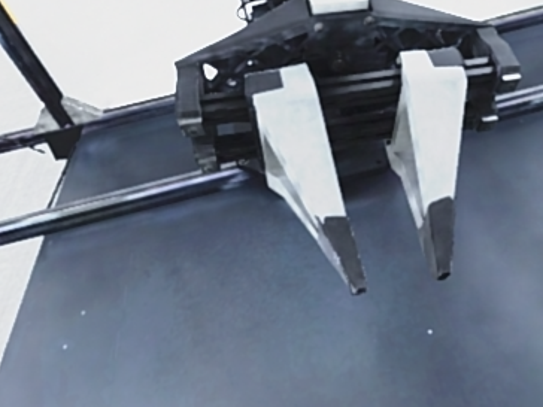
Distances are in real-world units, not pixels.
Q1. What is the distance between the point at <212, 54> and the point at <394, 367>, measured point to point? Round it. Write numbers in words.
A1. ten inches

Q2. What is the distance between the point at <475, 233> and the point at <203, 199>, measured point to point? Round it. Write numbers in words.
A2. eleven inches

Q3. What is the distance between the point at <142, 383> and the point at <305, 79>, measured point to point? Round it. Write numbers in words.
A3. eleven inches

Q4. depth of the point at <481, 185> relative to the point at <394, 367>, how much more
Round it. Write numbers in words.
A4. three inches

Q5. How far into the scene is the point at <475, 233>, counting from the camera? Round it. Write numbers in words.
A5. fifteen inches

